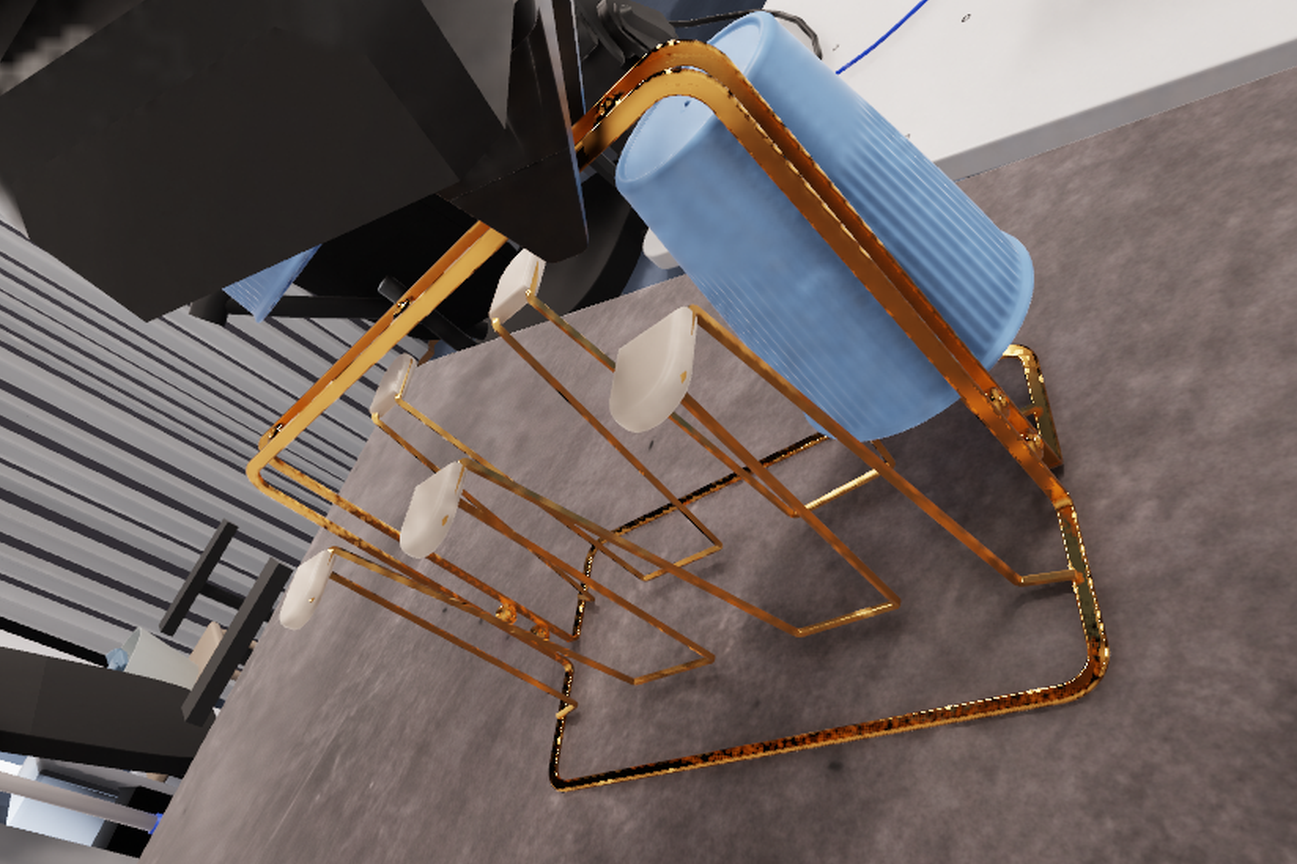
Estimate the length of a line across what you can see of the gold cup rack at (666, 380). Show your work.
Real span ≈ 19.9 cm
Edge pixels: (434, 264), (901, 731)
Span in the image = √((901 − 434)² + (731 − 264)²) = 660 px
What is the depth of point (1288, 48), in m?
0.277
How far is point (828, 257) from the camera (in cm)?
21.6
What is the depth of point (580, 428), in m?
0.520
